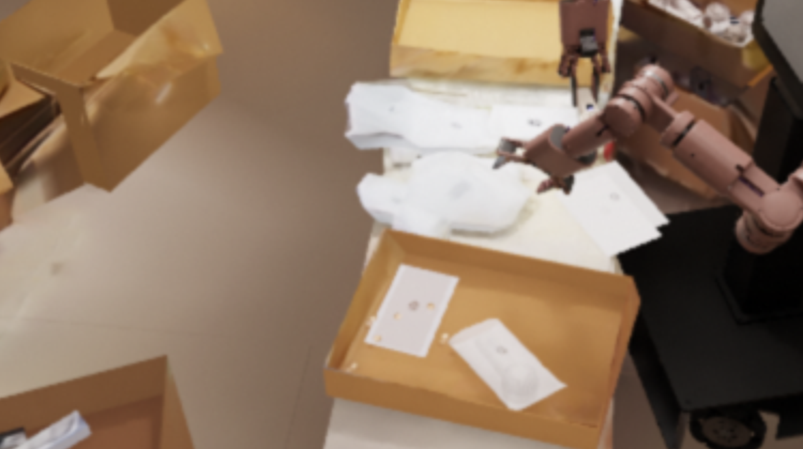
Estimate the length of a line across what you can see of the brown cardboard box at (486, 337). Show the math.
Physical span ≈ 45.4 cm
Endpoints: (349, 308), (620, 366)
Apparent span = √((620 − 349)² + (366 − 308)²) = 277 px
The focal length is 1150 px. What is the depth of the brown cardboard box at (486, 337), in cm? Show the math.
Depth = focal length × physical span / apparent span = 1150 × 45.4 / 277 = 188.5 cm
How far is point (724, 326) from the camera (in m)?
2.572
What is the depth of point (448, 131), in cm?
225.5
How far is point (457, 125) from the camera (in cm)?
226.8
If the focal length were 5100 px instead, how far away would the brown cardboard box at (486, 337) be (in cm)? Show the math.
Depth = focal length × physical span / apparent span = 5100 × 45.4 / 277 = 835.9 cm
